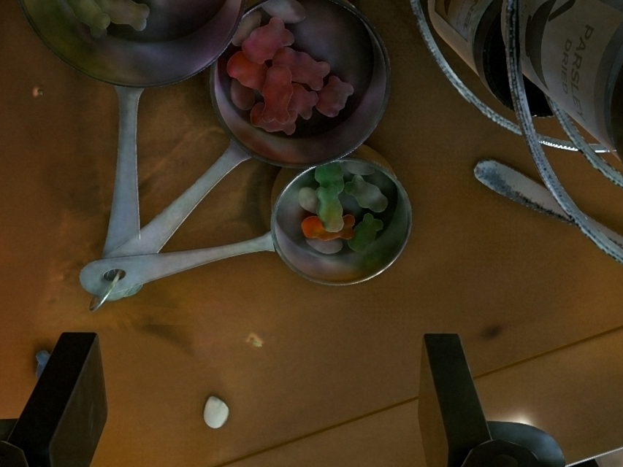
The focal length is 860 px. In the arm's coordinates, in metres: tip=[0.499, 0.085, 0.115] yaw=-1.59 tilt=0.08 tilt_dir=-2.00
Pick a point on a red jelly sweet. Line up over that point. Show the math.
Red jelly sweet: at (275, 93)
Going straight down, the gripper lands at: (245, 79)
Offset right in the image ~ 0.012 m
Offset up in the image ~ -0.005 m
Image right, in the arm's axes = (cos(yaw), sin(yaw)) = (cos(-1.59), sin(-1.59)) = (-0.019, -1.000)
Image up, in the arm's axes = (-sin(yaw), cos(yaw)) = (1.000, -0.019)
Move = offset right * image right + offset up * image up = 0.012 * (-0.019, -1.000) + (-0.005) * (1.000, -0.019) = (-0.005, -0.012) m
Goal = tip + move = (0.499, 0.085) + (-0.005, -0.012) = (0.494, 0.073) m
Distance to move = sqrt((-0.005)**2 + (-0.012)**2) = 0.013 m
Lined up already (within 0.02 m)? 0.013 < 0.02, so yes
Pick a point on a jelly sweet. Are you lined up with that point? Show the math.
Jelly sweet: at (325, 206)
Going straight down, the gripper lands at: (245, 79)
Offset right in the image ~ 0.034 m
Offset up in the image ~ -0.058 m
Image right, in the arm's axes = (cos(yaw), sin(yaw)) = (cos(-1.59), sin(-1.59)) = (-0.019, -1.000)
Image up, in the arm's axes = (-sin(yaw), cos(yaw)) = (1.000, -0.019)
Move = offset right * image right + offset up * image up = 0.034 * (-0.019, -1.000) + (-0.058) * (1.000, -0.019) = (-0.059, -0.033) m
Goal = tip + move = (0.499, 0.085) + (-0.059, -0.033) = (0.440, 0.052) m
Distance to move = sqrt((-0.059)**2 + (-0.033)**2) = 0.068 m
Lined up (within 0.02 m)? 0.068 >= 0.02, so no
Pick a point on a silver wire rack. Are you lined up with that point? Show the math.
Silver wire rack: at (598, 238)
Going straight down, the gripper lands at: (245, 79)
Offset right in the image ~ 0.092 m
Offset up in the image ~ 0.001 m
Image right, in the arm's axes = (cos(yaw), sin(yaw)) = (cos(-1.59), sin(-1.59)) = (-0.019, -1.000)
Image up, in the arm's axes = (-sin(yaw), cos(yaw)) = (1.000, -0.019)
Move = offset right * image right + offset up * image up = 0.092 * (-0.019, -1.000) + 0.001 * (1.000, -0.019) = (-0.001, -0.092) m
Goal = tip + move = (0.499, 0.085) + (-0.001, -0.092) = (0.498, -0.007) m
Distance to move = sqrt((-0.001)**2 + (-0.092)**2) = 0.092 m
Lined up (within 0.02 m)? 0.092 >= 0.02, so no
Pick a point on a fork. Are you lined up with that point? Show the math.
Fork: at (534, 197)
Going straight down, the gripper lands at: (245, 79)
Offset right in the image ~ 0.136 m
Offset up in the image ~ -0.062 m
Image right, in the arm's axes = (cos(yaw), sin(yaw)) = (cos(-1.59), sin(-1.59)) = (-0.019, -1.000)
Image up, in the arm's axes = (-sin(yaw), cos(yaw)) = (1.000, -0.019)
Move = offset right * image right + offset up * image up = 0.136 * (-0.019, -1.000) + (-0.062) * (1.000, -0.019) = (-0.065, -0.135) m
Goal = tip + move = (0.499, 0.085) + (-0.065, -0.135) = (0.434, -0.050) m
Distance to move = sqrt((-0.065)**2 + (-0.135)**2) = 0.150 m
Lined up (within 0.02 m)? 0.150 >= 0.02, so no
